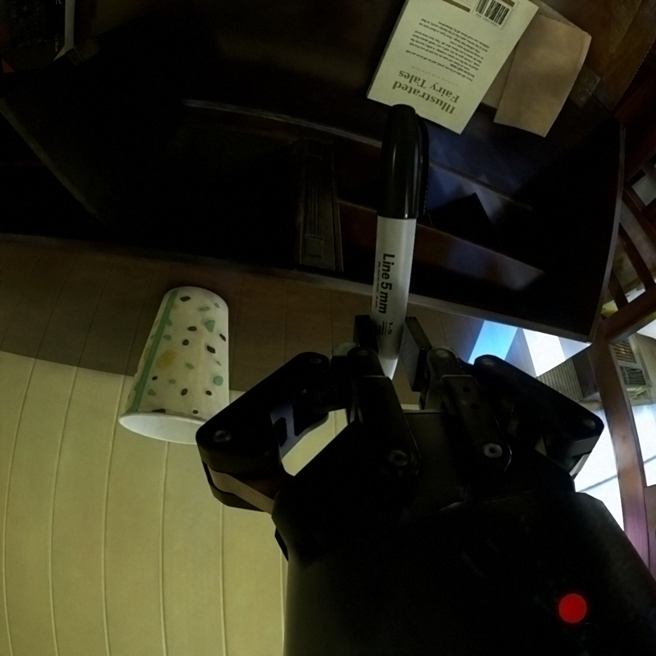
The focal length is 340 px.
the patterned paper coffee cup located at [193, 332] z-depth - 235 mm
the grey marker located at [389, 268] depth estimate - 147 mm
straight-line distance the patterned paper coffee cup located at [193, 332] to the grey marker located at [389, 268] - 155 mm
